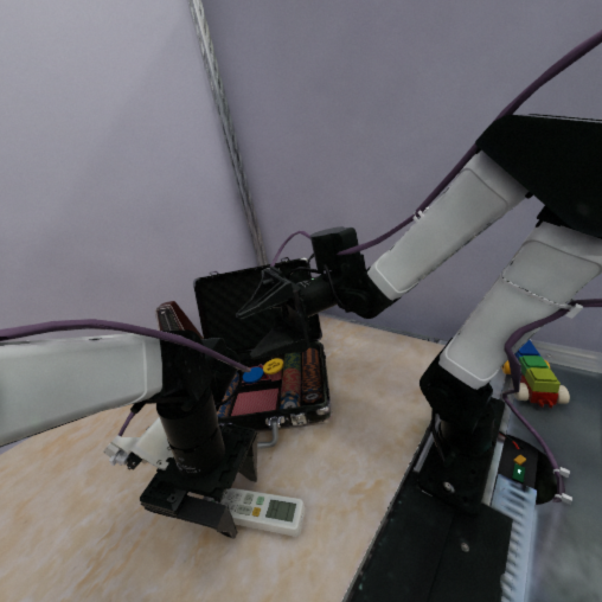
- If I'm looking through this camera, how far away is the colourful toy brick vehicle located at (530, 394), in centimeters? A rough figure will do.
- 43 cm.
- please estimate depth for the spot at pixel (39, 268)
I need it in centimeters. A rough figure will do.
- Close to 61 cm.
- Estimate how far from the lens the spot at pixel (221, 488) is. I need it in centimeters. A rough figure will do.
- It's roughly 31 cm from the lens.
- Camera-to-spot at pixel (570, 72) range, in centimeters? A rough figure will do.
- It's 38 cm away.
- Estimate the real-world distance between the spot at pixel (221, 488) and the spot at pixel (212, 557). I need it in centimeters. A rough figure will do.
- They're about 11 cm apart.
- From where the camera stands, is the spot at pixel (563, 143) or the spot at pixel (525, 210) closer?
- The spot at pixel (563, 143), I think.
